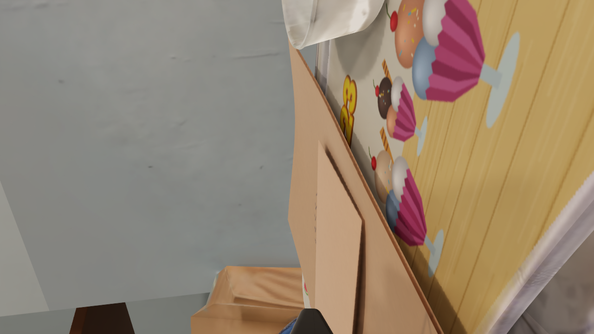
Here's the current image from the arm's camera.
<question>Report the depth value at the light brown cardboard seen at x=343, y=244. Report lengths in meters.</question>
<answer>0.337 meters</answer>
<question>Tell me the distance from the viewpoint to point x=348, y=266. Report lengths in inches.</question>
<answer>12.9 inches</answer>
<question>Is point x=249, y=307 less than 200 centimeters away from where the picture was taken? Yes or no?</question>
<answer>yes</answer>
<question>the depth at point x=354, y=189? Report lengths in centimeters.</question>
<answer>30.2 centimeters</answer>
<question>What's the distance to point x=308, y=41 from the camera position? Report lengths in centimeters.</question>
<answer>27.5 centimeters</answer>
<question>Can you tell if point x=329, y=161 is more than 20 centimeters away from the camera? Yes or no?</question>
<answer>yes</answer>
